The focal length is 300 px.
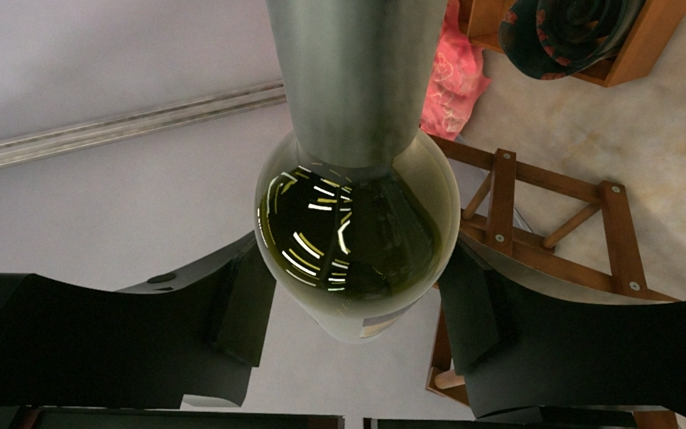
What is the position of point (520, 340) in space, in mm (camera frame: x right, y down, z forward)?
(45, 32, 76)

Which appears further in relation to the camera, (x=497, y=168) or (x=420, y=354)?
(x=420, y=354)

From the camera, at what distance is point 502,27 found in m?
0.274

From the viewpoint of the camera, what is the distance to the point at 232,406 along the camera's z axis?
110 millimetres

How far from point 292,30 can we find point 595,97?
0.373 m

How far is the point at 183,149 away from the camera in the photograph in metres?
0.511

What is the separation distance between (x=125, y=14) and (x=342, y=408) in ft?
1.894

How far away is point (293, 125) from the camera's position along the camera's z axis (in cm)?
6.4

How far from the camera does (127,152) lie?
0.501 m

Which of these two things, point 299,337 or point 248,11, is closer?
point 299,337

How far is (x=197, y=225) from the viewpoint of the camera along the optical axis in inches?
17.70

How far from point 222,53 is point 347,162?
53.9 centimetres

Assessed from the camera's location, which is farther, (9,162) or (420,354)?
(9,162)

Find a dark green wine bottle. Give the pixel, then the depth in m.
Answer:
(339, 187), 0.070 m

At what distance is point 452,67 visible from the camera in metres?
0.370

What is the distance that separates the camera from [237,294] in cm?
9.3

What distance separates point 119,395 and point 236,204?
0.440 meters

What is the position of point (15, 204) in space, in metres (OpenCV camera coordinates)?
(-0.486, -0.015, 0.446)
